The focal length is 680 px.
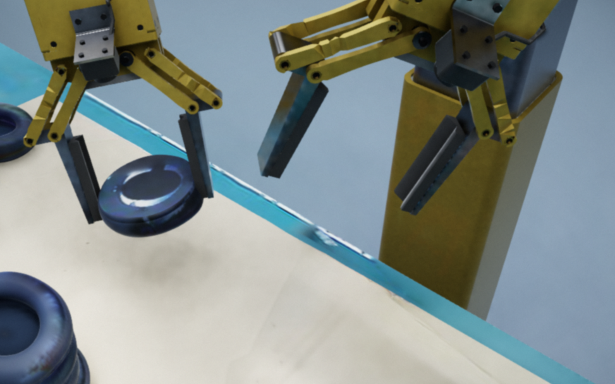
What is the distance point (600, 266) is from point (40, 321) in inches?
58.89

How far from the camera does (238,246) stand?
633mm

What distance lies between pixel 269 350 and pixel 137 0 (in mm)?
283

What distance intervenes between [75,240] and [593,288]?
4.347 feet

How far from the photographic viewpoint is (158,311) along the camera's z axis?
1.882 feet

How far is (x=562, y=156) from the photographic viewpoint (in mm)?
1987

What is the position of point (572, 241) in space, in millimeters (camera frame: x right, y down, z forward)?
(674, 126, 1717)

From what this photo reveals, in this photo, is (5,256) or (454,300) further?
(454,300)

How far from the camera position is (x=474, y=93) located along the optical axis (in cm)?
38.9

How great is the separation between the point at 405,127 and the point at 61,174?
16.90 inches

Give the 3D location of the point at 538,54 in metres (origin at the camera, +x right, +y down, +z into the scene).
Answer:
(0.262, -0.156, 0.768)

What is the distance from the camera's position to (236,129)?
2.034 metres

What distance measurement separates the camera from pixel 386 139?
2019 millimetres

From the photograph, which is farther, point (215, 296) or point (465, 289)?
point (465, 289)

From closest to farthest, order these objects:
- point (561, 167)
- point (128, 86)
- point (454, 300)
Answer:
1. point (454, 300)
2. point (561, 167)
3. point (128, 86)

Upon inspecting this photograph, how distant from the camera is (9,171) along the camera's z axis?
704 millimetres

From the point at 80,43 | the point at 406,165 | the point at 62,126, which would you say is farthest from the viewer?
the point at 406,165

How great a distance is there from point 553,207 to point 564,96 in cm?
58.7

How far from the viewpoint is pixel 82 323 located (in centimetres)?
56.2

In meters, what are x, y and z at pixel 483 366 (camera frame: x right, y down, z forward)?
(0.140, 0.139, 0.541)

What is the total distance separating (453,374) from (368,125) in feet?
5.176

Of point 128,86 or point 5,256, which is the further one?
point 128,86

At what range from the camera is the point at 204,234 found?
644 mm
